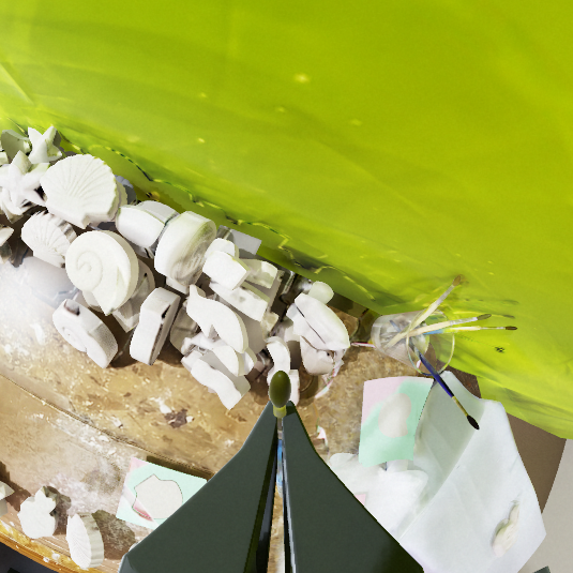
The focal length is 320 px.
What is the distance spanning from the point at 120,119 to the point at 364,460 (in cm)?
42.3

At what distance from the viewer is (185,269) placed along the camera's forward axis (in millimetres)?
263

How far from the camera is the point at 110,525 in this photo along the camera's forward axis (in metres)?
0.255

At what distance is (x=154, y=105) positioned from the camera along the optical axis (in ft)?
0.522

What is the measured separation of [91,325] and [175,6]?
0.254 m

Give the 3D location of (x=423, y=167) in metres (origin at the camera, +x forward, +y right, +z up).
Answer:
(0.127, 0.061, 0.053)

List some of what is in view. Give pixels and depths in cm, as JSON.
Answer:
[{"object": "green square slab", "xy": [126, 502], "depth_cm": 25.2}, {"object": "spiral shell", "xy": [110, 285], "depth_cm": 25.3}]

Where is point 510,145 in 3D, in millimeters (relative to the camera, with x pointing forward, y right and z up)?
(86, 79, 50)

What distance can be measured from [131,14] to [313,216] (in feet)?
0.652

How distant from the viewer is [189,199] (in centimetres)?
30.9

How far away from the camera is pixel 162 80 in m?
0.130

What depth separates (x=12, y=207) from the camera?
0.799ft

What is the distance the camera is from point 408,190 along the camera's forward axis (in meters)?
0.153

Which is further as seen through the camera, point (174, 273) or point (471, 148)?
point (174, 273)

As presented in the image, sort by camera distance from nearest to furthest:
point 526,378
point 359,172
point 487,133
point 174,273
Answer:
1. point 487,133
2. point 359,172
3. point 174,273
4. point 526,378

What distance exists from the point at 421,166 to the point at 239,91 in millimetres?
87

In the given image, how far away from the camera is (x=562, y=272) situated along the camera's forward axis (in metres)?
0.145
